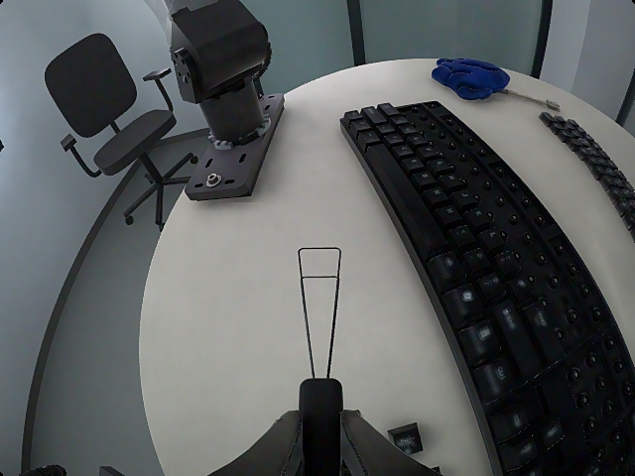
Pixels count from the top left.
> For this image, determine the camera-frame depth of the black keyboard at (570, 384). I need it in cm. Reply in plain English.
Close to 9.7 centimeters.
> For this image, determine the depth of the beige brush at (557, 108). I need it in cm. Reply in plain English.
Close to 28.0 centimeters.
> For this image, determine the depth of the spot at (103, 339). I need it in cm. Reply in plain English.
Close to 97.2 centimeters.
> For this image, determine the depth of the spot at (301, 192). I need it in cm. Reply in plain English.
Close to 24.2 centimeters.
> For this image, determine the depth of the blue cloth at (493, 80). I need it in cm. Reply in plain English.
Close to 28.4 centimeters.
